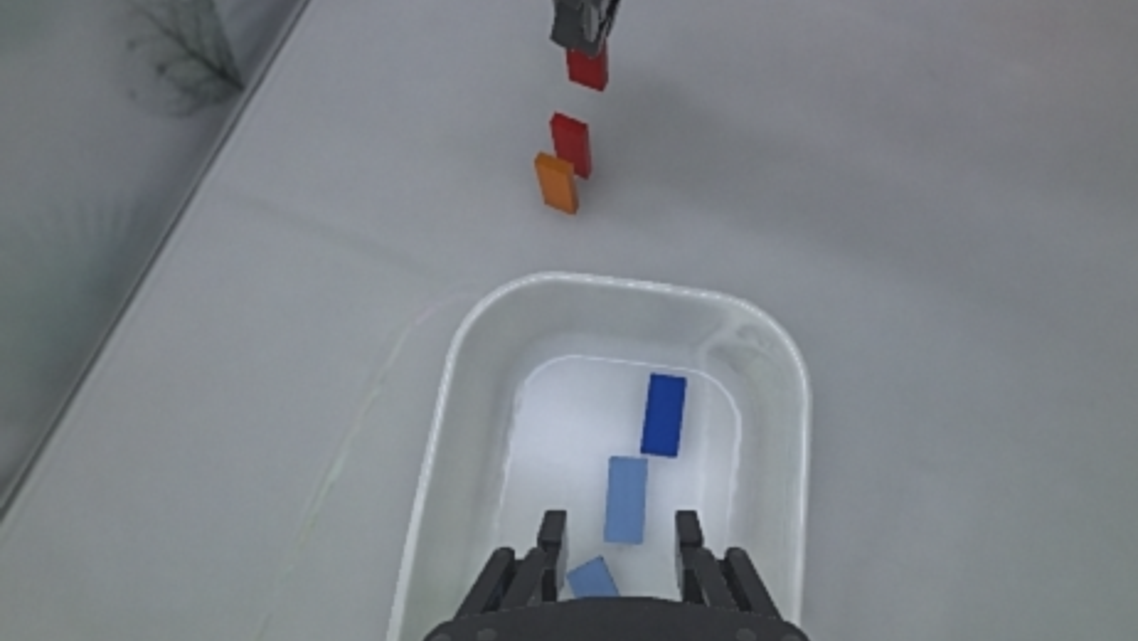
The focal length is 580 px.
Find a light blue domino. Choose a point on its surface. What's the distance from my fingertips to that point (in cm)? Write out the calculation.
Where the fingertips would meet: pixel (620, 536), depth ≈ 20.2 cm
Light blue domino: pixel (617, 494), depth ≈ 29.3 cm
Ahead = object depth − fingertip depth = 29.3 − 20.2 = 9.1 cm
Right of the fingertips ≈ -0.3 cm
Down from the fingertips ≈ 0.4 cm
Straight-line distance = √(ahead² + right² + down²) = √(9.1² + (-0.3)² + 0.4²) = 9.1 cm
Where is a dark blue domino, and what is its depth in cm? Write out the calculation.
Pixel: (661, 440)
Edges: (658, 456), (668, 375)
Span in the image = √((668 − 658)² + (456 − 375)²) = 82 px
Physical span ≈ 4.3 cm
Distance from the camera = focal length × physical span ÷ span in the image = 580 × 4.3 ÷ 82 = 30.4 cm
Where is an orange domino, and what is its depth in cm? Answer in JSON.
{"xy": [560, 173], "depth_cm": 30.1}
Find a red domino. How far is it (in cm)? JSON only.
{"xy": [572, 139], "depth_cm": 31.2}
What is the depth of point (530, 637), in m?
0.134
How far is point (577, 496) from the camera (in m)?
0.301
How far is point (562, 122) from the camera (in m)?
0.307
